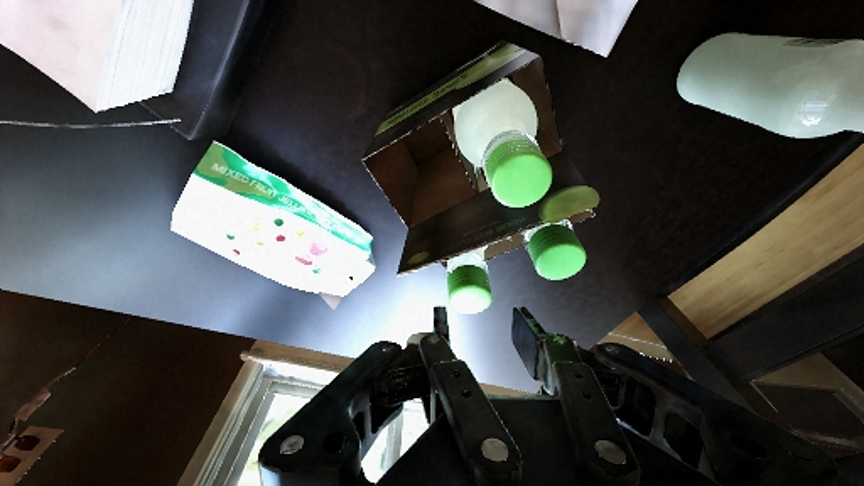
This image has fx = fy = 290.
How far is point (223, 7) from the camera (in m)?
0.196
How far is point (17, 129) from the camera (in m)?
0.279
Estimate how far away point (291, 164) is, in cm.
29.6
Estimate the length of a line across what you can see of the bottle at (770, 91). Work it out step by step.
Physical span ≈ 6.2 cm
Endpoints: (768, 129), (774, 35)
Span in pixels = √((774 - 768)² + (129 - 35)²) = 94 px
